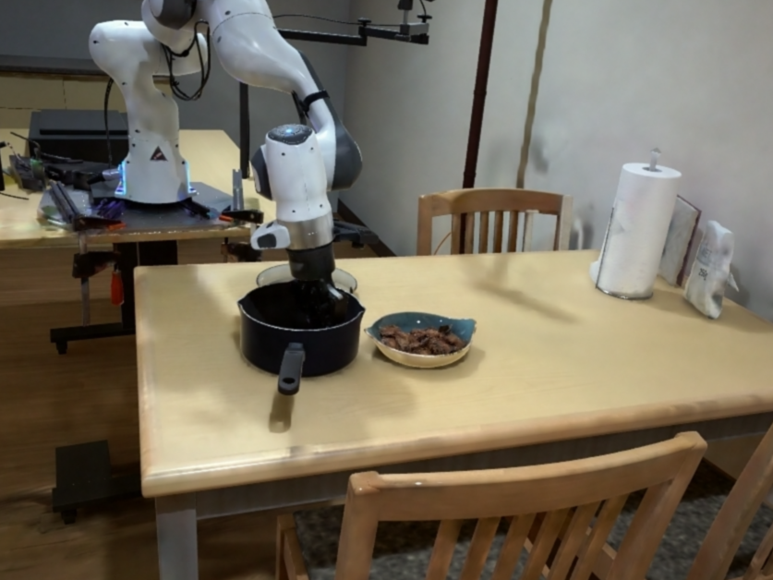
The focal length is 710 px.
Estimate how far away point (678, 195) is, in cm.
173.7
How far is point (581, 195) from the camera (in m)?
2.205
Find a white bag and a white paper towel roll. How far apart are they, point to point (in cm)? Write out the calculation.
White bag: at (702, 293), depth ≈ 154.7 cm
White paper towel roll: at (642, 216), depth ≈ 152.1 cm
Offset in the image plane ≈ 21.6 cm
Depth offset = 154.7 - 152.1 = 2.6 cm
Distance = √(offset in the image plane² + depth offset²) = √(21.6² + 2.6²) = 21.8 cm
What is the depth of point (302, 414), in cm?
106.0
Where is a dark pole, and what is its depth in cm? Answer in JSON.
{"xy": [486, 45], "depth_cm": 226.4}
